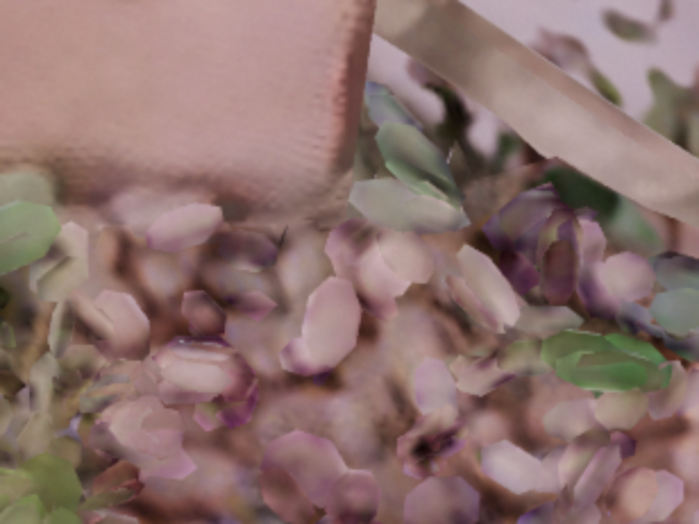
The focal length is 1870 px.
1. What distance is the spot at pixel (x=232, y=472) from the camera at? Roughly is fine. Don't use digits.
Forty-six centimetres
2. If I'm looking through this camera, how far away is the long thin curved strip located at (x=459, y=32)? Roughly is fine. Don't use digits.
Fifty-one centimetres
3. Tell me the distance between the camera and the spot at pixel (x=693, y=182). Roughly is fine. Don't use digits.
Fifty-one centimetres
